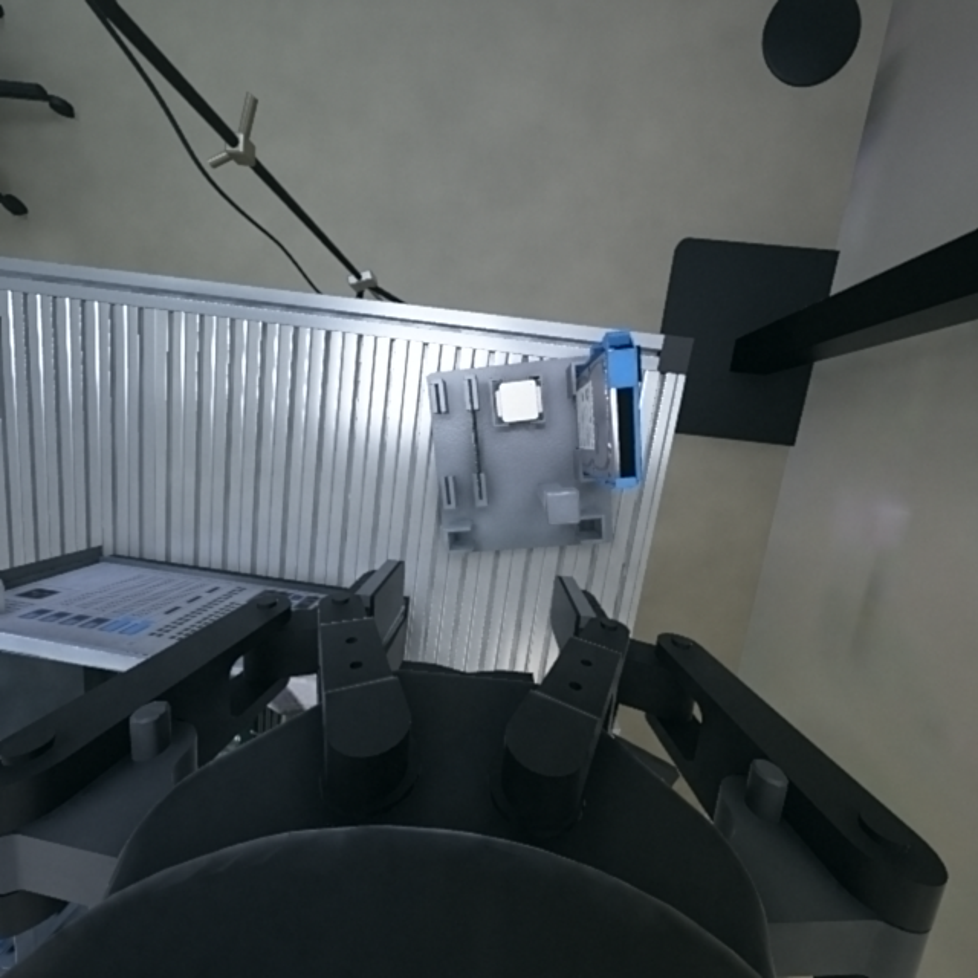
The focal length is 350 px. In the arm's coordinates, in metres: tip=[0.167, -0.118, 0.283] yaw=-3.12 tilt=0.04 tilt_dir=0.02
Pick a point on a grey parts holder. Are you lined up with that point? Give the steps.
Grey parts holder: at (512, 503)
Where the gripper would land: (500, 493)
Error right in the image ≈ 0.016 m
Error up in the image ≈ -0.011 m
Image right, in the arm's axes = (cos(yaw), sin(yaw)) = (cos(-3.12), sin(-3.12)) = (-1.000, -0.022)
Image up, in the arm's axes = (-sin(yaw), cos(yaw)) = (0.022, -1.000)
Move = error right × image right + error up × image up = 0.016 × (-1.000, -0.022) + (-0.011) × (0.022, -1.000) = (-0.016, 0.011) m
Goal = tip + move = (0.167, -0.118) + (-0.016, 0.011) = (0.151, -0.107) m
Length of the move = √((-0.016)² + 0.011²) = 0.019 m
Lined up (within 0.02 m)? 0.019 < 0.02, so yes
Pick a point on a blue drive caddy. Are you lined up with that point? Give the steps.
Blue drive caddy: at (599, 391)
Where the gripper would land: (500, 493)
Error right in the image ≈ 0.074 m
Error up in the image ≈ 0.110 m
Image right, in the arm's axes = (cos(yaw), sin(yaw)) = (cos(-3.12), sin(-3.12)) = (-1.000, -0.022)
Image up, in the arm's axes = (-sin(yaw), cos(yaw)) = (0.022, -1.000)
Move = error right × image right + error up × image up = 0.074 × (-1.000, -0.022) + 0.110 × (0.022, -1.000) = (-0.072, -0.112) m
Goal = tip + move = (0.167, -0.118) + (-0.072, -0.112) = (0.095, -0.230) m
Length of the move = √((-0.072)² + (-0.112)²) = 0.133 m
Lined up (within 0.02 m)? 0.133 ≥ 0.02, so no
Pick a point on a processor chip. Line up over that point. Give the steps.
Processor chip: at (512, 402)
Where the gripper would land: (500, 493)
Error right in the image ≈ 0.004 m
Error up in the image ≈ 0.107 m
Image right, in the arm's axes = (cos(yaw), sin(yaw)) = (cos(-3.12), sin(-3.12)) = (-1.000, -0.022)
Image up, in the arm's axes = (-sin(yaw), cos(yaw)) = (0.022, -1.000)
Move = error right × image right + error up × image up = 0.004 × (-1.000, -0.022) + 0.107 × (0.022, -1.000) = (-0.002, -0.107) m
Goal = tip + move = (0.167, -0.118) + (-0.002, -0.107) = (0.165, -0.225) m
Length of the move = √((-0.002)² + (-0.107)²) = 0.107 m
Lined up already (within 0.02 m)? 0.107 ≥ 0.02, so no
